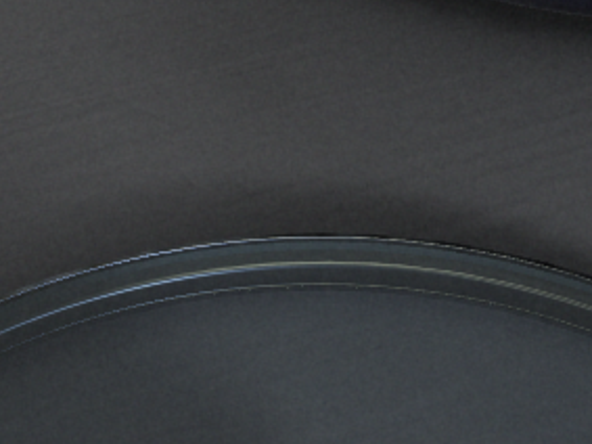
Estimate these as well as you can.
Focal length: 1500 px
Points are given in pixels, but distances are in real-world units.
**Question:** Compute the norm of the vector from pixel x=214, y=51 to pixel x=111, y=191.
**Answer:** 0.057 meters.

**Question:** how far between pixel x=308, y=141 and pixel x=220, y=21
**Answer:** 0.054 meters.

**Question:** How far off is pixel x=126, y=258 from whoever took this picture?
**Answer:** 0.308 meters.

**Question:** Determine whether pixel x=308, y=141 is positioned at a distance of less than 0.2 meters from the camera. Write 1 for yes and 0 for no.
**Answer:** 0

